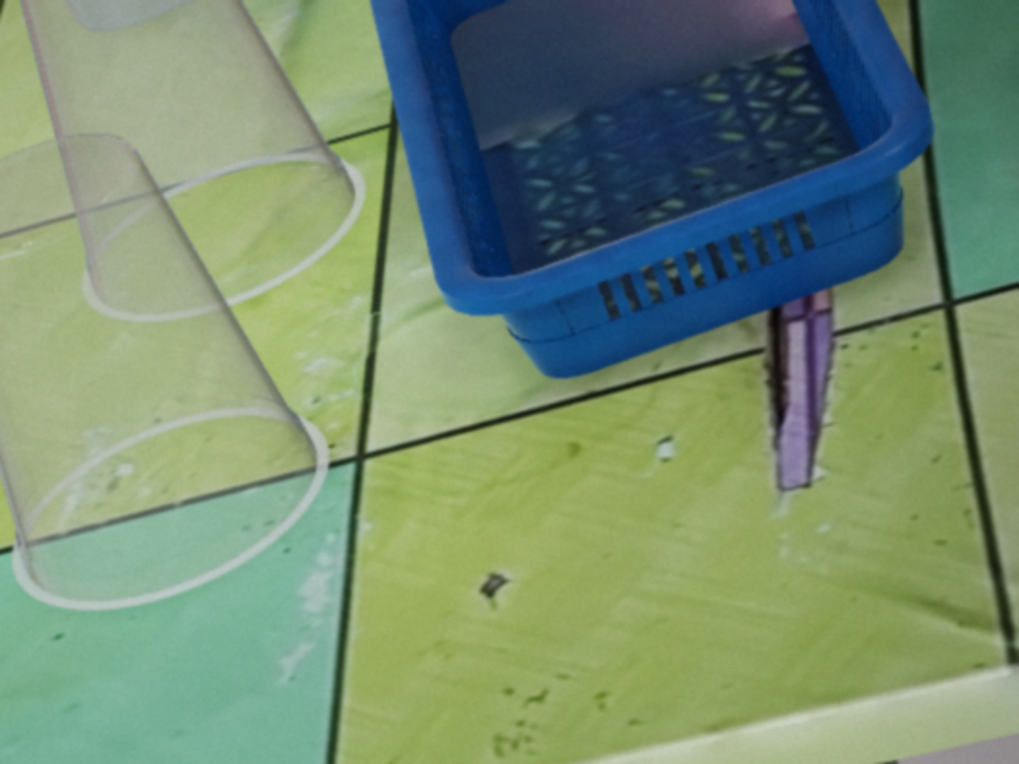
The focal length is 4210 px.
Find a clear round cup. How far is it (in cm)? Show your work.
Pixel: (131, 448)
Edge pixels: (73, 135), (191, 589)
Span in pixels = √((191 - 73)² + (589 - 135)²) = 469 px
Physical span ≈ 14.5 cm
Distance = focal length · physical span / span in pixels = 4210 · 14.5 / 469 = 130.2 cm
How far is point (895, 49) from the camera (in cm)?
133.4
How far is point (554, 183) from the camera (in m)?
1.439
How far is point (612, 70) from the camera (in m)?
1.496
